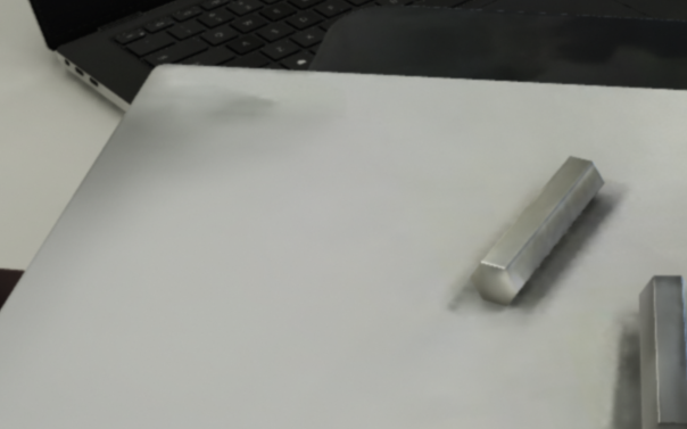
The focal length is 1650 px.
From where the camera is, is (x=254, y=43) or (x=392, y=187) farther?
(x=254, y=43)

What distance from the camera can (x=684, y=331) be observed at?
407 mm

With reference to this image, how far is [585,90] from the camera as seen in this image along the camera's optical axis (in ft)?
1.74

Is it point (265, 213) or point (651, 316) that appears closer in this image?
point (651, 316)

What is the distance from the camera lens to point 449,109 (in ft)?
1.73

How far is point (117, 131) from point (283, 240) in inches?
3.36

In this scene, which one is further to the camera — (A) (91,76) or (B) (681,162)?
(A) (91,76)

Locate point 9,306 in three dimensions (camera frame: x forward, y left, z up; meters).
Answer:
(0.461, 0.092, -0.025)

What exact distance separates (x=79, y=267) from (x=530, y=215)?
0.13 metres

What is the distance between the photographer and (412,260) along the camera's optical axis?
18.21 inches

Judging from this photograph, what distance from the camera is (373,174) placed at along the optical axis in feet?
1.64

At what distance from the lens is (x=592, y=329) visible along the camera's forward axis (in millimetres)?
431

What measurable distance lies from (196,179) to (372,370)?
108 mm

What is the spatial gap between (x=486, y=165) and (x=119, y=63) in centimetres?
41.0

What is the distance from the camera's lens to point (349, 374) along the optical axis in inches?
16.72

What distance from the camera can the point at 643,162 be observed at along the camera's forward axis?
49.3 centimetres

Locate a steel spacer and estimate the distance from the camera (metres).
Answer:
(672, 405), 0.386 metres

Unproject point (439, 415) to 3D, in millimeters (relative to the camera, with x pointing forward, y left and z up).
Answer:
(409, -24, -50)
